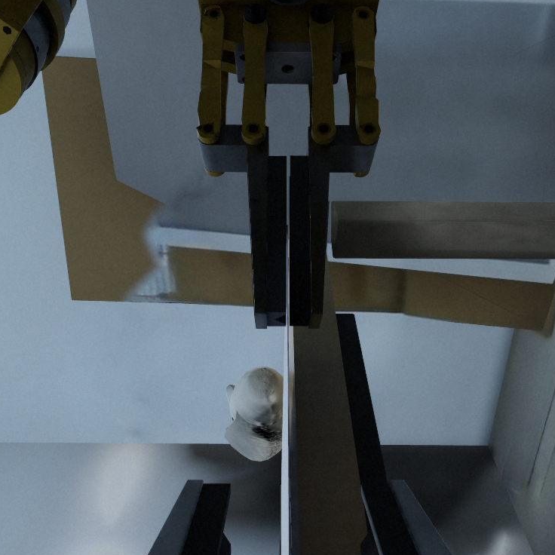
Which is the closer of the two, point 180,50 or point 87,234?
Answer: point 180,50
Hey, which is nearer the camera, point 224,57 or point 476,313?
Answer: point 224,57
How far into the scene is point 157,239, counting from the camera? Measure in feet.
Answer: 5.6
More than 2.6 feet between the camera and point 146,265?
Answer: Yes.
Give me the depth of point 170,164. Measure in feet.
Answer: 5.1
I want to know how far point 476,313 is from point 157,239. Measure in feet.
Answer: 3.0
